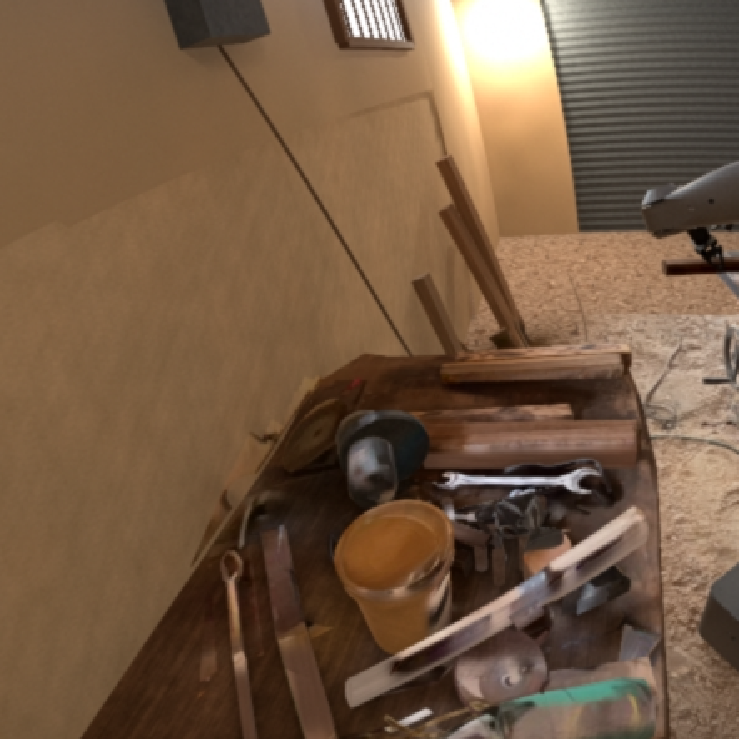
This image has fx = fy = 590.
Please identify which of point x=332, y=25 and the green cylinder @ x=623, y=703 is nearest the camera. green cylinder @ x=623, y=703
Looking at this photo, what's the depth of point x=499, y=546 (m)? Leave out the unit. 0.893
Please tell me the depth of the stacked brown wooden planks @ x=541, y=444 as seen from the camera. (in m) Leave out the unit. 1.091
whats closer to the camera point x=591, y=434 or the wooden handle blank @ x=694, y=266 point x=591, y=434
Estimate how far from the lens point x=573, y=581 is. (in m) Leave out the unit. 0.773
